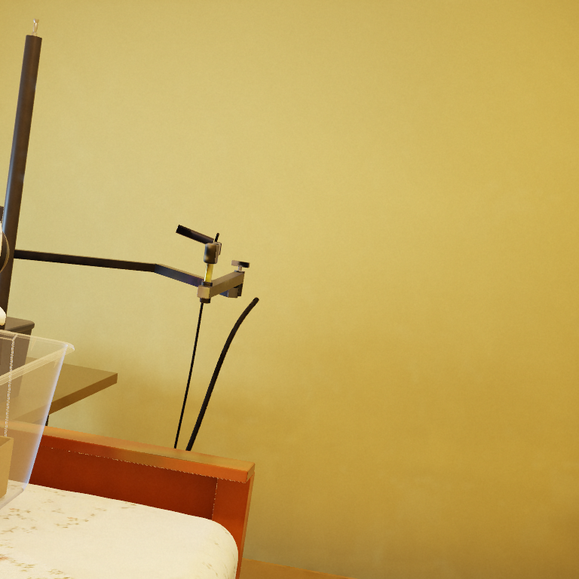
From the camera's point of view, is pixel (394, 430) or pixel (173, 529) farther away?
Pixel (394, 430)
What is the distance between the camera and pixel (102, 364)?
3.80 m
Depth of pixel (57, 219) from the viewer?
3.78 m
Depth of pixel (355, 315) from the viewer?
3.70 m
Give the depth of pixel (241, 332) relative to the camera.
3.75 m
